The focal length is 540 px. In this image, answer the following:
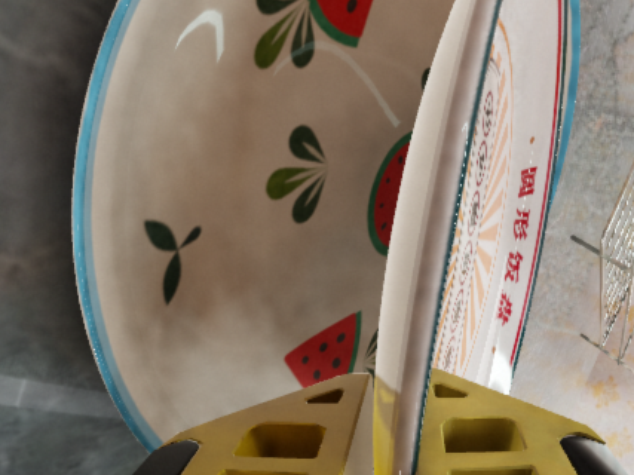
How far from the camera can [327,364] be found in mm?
156

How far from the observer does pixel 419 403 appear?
0.054 metres

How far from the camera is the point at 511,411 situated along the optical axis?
0.227 ft

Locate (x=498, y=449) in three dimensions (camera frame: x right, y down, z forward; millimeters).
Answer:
(26, 31, 71)

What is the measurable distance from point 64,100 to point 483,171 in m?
0.100

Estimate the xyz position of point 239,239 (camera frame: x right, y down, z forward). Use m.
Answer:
(-0.017, 0.000, 0.116)

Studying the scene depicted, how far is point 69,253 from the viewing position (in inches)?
3.75

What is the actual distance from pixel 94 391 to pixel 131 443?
0.067 feet

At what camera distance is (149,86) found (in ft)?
0.269

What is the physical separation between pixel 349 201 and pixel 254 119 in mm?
41

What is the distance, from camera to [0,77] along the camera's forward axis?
0.075 metres

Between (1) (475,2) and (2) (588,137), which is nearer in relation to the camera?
(1) (475,2)

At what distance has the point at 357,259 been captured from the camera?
15.0 cm

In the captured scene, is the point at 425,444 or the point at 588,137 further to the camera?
the point at 588,137

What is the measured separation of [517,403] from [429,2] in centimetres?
11.1

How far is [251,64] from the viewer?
0.101 meters
